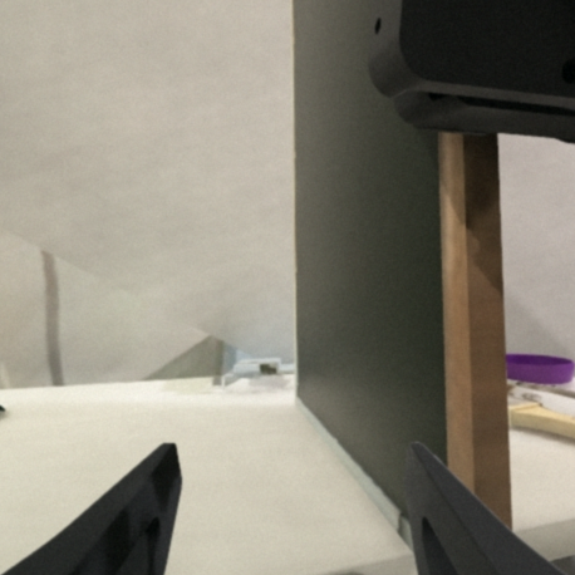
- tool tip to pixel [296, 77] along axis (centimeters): 32.4
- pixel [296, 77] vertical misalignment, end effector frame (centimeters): up 9.9
